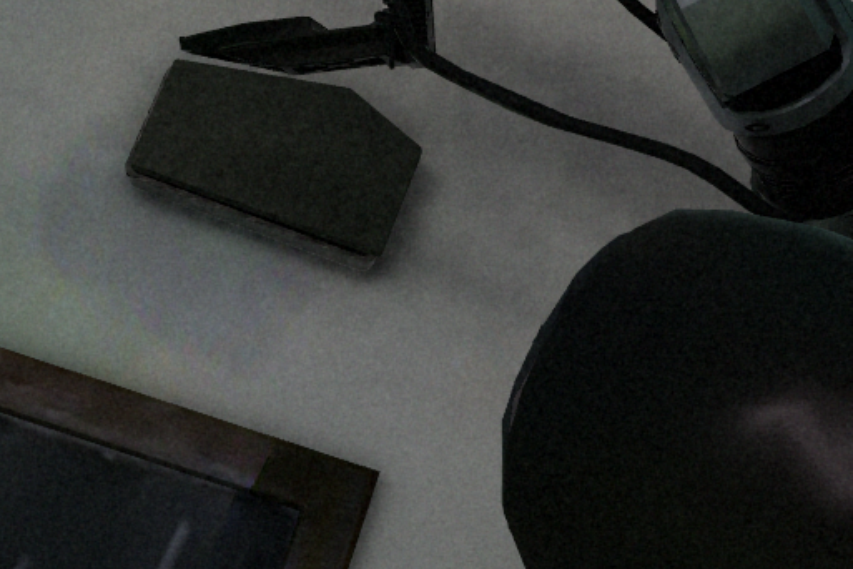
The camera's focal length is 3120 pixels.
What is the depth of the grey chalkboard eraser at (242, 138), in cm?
126.0
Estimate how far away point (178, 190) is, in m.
1.260
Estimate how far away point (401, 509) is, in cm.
123.1
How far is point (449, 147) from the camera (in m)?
1.294
